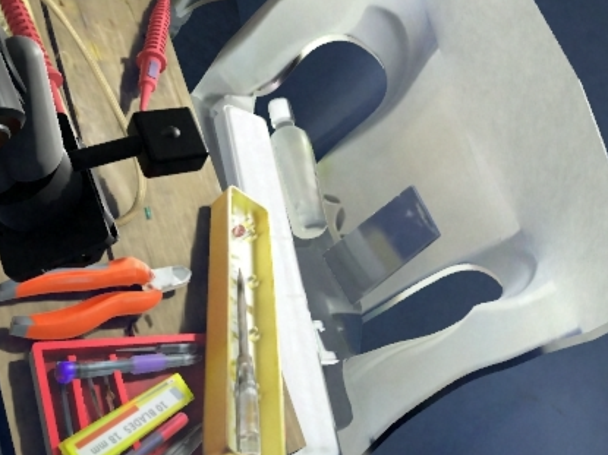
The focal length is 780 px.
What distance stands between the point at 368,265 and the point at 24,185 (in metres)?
0.522

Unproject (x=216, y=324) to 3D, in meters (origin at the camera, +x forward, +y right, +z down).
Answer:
(0.692, -0.074, 0.082)

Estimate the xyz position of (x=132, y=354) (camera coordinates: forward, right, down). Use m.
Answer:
(0.662, -0.137, 0.102)

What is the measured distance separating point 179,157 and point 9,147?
104 millimetres

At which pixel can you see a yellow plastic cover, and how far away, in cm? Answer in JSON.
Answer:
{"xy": [261, 288], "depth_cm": 76.6}

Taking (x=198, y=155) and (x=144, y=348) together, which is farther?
(x=144, y=348)

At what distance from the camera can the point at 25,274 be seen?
20.11 inches

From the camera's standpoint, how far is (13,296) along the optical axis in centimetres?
62.2

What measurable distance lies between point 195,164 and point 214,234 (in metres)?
0.237

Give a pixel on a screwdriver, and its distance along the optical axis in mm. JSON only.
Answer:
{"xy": [245, 400], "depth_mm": 662}

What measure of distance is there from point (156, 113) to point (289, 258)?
0.372 m

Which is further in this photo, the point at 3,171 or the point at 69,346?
the point at 69,346

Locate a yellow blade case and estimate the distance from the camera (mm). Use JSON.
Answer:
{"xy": [117, 430], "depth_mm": 604}

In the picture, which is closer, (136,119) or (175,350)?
(136,119)

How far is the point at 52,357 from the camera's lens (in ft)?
2.036

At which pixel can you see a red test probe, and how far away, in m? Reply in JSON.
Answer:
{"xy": [151, 69], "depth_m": 0.824}

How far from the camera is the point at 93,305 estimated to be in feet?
2.099

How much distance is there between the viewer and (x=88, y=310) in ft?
2.081

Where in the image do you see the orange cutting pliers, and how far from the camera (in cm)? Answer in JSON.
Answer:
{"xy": [44, 324], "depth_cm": 61.2}

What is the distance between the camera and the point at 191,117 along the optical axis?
1.770 ft

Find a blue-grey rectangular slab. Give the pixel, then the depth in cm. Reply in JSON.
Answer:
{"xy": [390, 234], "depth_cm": 92.9}

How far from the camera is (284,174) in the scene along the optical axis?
955mm

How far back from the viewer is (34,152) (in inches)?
18.22
